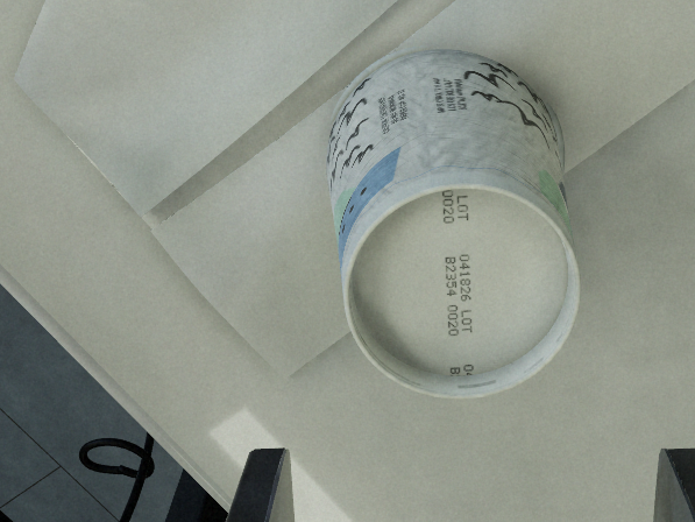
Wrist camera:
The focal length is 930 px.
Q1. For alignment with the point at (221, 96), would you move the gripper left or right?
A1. From what I can see, left.

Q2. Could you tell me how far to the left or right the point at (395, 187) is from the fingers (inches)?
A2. It comes to 0.6 in left.

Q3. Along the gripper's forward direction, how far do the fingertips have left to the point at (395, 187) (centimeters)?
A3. 8.3 cm from the fingertips.

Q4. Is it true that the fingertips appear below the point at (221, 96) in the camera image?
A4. Yes.

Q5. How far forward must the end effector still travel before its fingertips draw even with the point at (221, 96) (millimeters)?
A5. The point at (221, 96): 185 mm.

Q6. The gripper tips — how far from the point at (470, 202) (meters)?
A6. About 0.086 m from the point at (470, 202).

